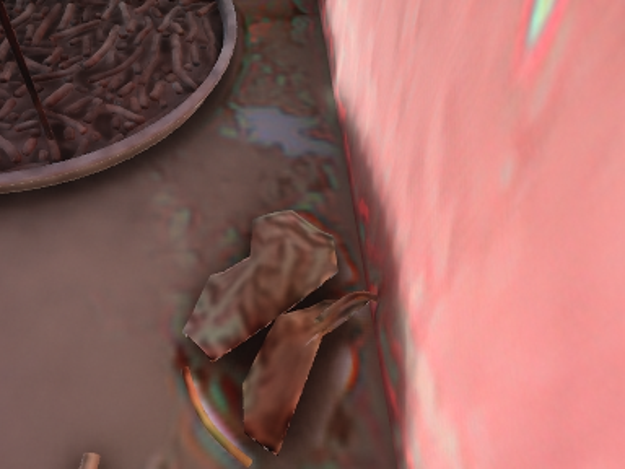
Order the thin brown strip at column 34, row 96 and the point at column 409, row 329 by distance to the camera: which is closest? point at column 409, row 329
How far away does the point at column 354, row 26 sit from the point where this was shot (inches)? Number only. 6.6
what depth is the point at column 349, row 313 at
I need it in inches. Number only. 5.5
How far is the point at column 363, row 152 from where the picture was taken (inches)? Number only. 6.1
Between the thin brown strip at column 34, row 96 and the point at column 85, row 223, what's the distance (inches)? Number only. 1.6
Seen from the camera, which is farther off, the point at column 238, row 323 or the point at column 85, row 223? point at column 85, row 223
